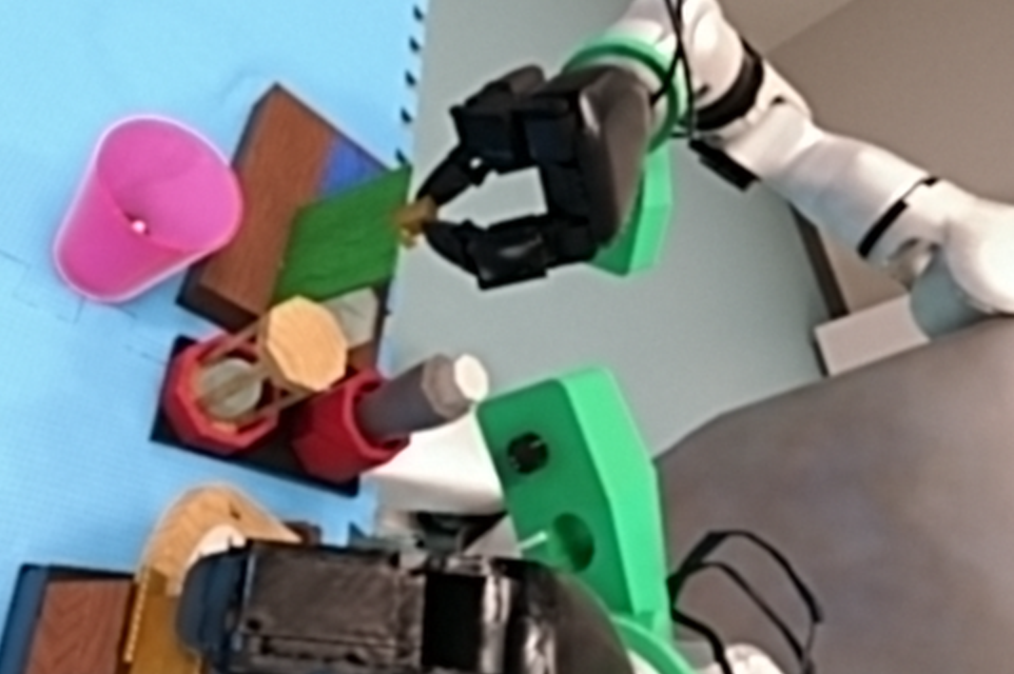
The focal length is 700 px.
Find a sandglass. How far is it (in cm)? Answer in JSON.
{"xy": [300, 348], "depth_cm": 33.3}
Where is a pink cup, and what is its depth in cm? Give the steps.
Pixel: (203, 215)
Edges: (115, 300), (192, 133)
Size in the image = √((192 - 115)² + (300 - 133)²) = 184 px
Actual size ≈ 10.0 cm
Distance = focal length × actual size / size in the image = 700 × 10.0 / 184 = 38.0 cm
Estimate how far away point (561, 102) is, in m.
0.309
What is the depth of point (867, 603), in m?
0.366
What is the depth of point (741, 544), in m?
0.423
